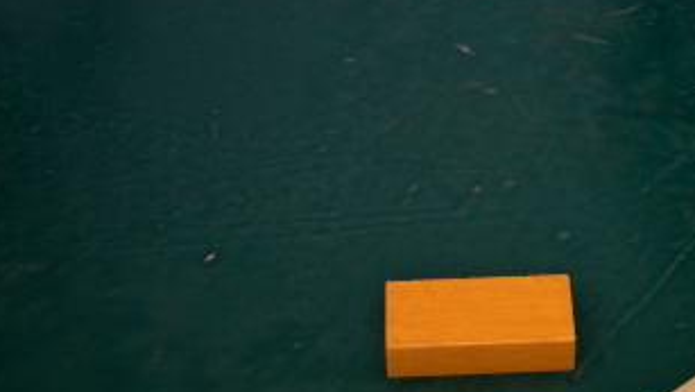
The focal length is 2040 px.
**How wide must the gripper open to fit around the orange wood block near column 433, row 345?
A: 9.7 centimetres B: 4.4 centimetres C: 3.0 centimetres D: 6.6 centimetres**
C

**What is the longest dimension of the orange wood block near column 433, row 345?
A: 3.5 centimetres B: 5.8 centimetres**
B

**Distance of the orange wood block near column 433, row 345 from the lens?
A: 7.5 centimetres B: 62.0 centimetres C: 30.6 centimetres D: 15.1 centimetres**
B

